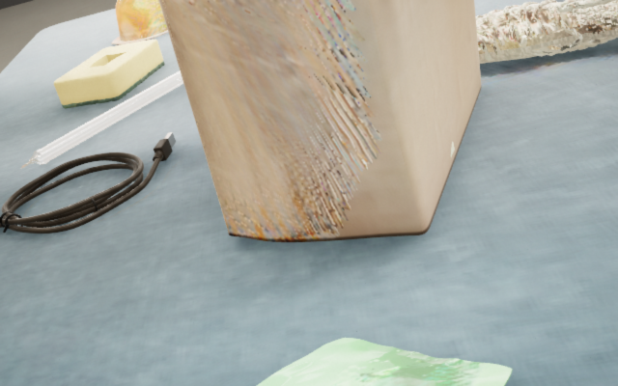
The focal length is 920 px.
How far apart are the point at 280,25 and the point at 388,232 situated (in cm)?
12.8

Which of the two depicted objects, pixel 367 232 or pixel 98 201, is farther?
pixel 98 201

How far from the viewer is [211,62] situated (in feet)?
1.59

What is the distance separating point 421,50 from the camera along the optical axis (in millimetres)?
507

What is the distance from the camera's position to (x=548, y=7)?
2.264 feet

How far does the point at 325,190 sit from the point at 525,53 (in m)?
0.27

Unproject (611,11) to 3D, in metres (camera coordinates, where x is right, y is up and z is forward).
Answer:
(0.220, 0.133, 0.668)

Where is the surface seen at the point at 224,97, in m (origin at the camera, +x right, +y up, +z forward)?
(-0.045, 0.051, 0.493)

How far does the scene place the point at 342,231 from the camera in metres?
0.51

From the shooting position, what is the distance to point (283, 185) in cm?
50.8

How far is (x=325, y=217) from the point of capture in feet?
1.67

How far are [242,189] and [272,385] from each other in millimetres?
157

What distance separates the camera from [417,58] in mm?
499

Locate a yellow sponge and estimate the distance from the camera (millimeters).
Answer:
[114,76], 903 millimeters

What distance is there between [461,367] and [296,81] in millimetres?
176

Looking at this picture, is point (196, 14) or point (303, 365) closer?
point (303, 365)

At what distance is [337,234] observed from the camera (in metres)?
0.51

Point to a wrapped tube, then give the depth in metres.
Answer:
(110,119), 0.825 metres

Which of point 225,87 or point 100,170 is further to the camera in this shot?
point 100,170
